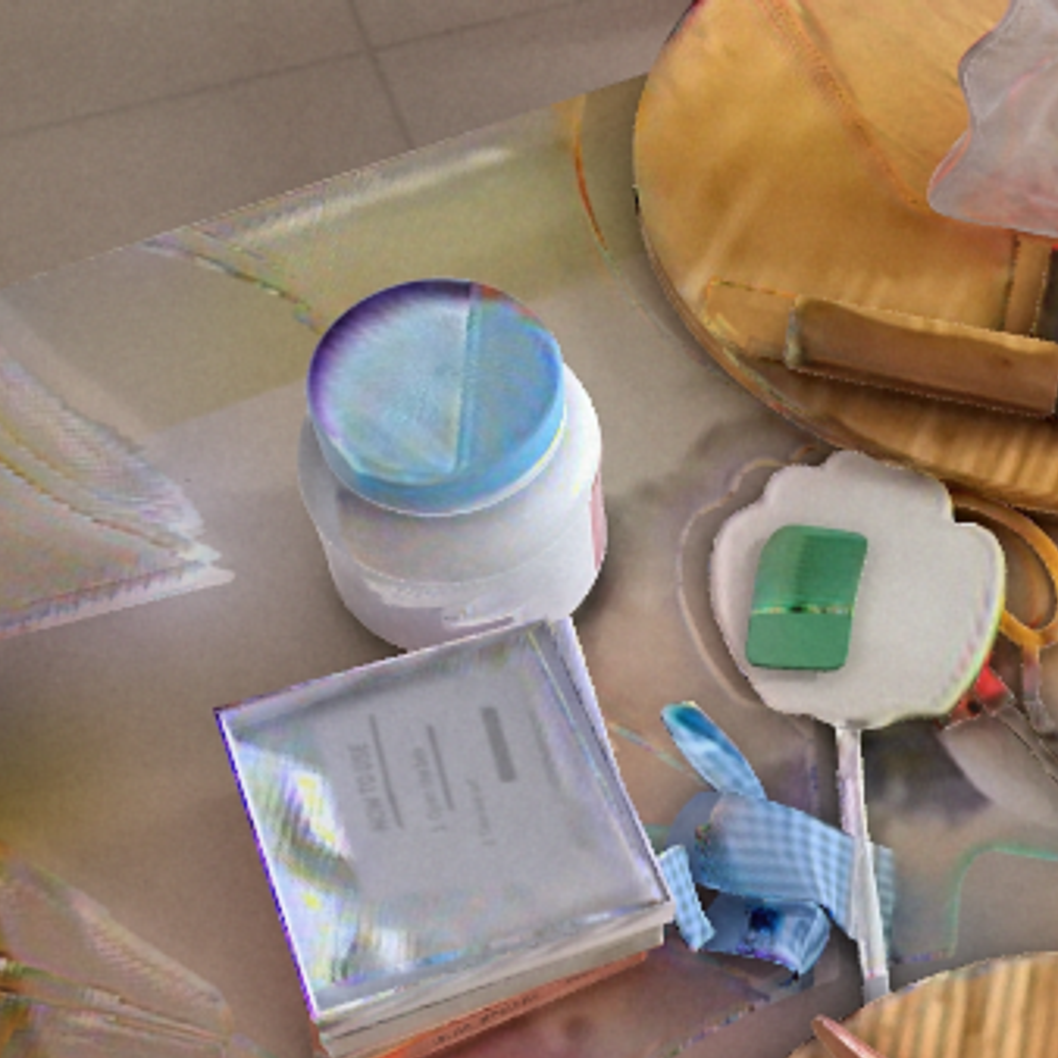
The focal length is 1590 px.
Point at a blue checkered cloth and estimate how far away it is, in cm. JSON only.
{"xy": [743, 827], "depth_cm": 59.6}
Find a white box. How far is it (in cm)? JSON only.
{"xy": [464, 840], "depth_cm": 55.7}
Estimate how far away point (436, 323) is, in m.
0.598
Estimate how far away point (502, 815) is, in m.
0.561
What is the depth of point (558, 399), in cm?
58.7
